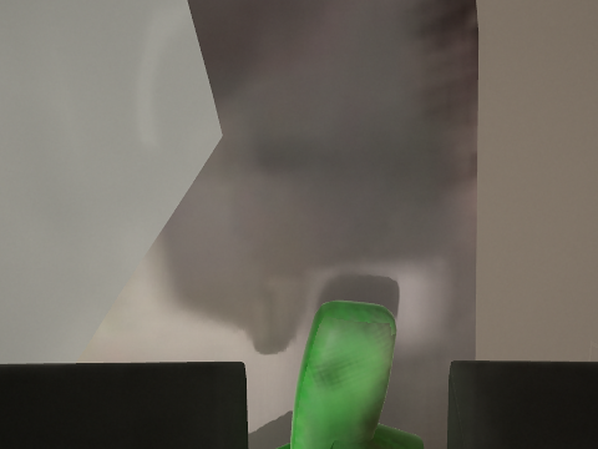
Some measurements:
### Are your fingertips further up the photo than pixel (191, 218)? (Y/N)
N.

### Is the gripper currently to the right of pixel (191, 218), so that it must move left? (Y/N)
Y.

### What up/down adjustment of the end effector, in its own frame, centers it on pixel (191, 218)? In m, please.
up 0.024

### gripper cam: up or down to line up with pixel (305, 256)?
up

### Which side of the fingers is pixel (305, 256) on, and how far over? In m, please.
left 0.006

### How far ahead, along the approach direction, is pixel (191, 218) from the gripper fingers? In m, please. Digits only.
0.007

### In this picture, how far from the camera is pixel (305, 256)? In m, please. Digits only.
0.085

